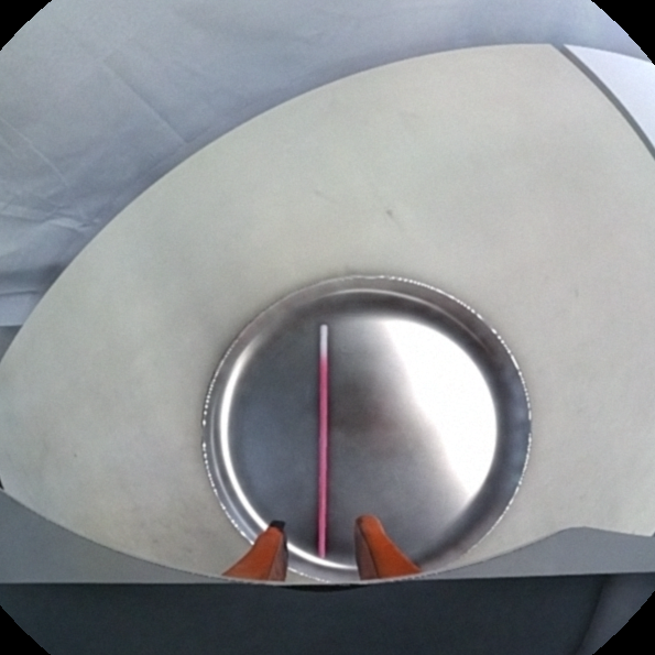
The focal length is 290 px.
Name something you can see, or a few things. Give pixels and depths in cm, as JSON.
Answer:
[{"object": "pink thin stick", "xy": [324, 436], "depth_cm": 20.6}, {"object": "round metal plate", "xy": [434, 404], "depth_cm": 20.3}]

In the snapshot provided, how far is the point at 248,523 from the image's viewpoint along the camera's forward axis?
20.6 cm

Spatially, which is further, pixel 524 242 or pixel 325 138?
pixel 325 138

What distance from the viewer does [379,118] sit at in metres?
0.23

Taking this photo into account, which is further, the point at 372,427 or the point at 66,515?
the point at 66,515

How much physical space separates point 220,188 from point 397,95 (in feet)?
0.68

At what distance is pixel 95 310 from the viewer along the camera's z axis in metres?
0.26

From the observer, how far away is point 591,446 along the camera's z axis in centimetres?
17.7

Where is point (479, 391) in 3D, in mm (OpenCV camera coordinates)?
(115, 48, 198)

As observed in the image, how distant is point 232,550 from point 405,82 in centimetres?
51.4

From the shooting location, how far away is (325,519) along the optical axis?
0.675ft

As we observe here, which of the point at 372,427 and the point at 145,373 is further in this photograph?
the point at 145,373

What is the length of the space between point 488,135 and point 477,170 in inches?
2.03

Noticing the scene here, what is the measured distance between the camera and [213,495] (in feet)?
0.73

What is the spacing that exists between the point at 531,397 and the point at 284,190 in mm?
272

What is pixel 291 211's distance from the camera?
0.764 feet

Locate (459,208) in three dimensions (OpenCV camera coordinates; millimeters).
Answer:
(110, -99, 213)

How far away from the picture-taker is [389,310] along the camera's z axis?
212 millimetres
